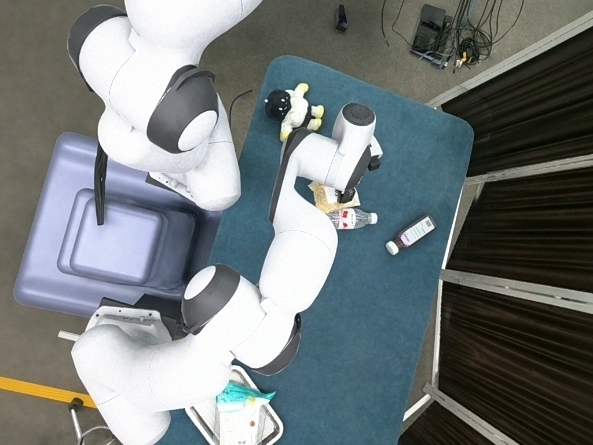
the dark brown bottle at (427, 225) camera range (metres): 1.34
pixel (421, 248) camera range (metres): 1.38
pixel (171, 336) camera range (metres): 1.20
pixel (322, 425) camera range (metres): 1.30
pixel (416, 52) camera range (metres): 2.17
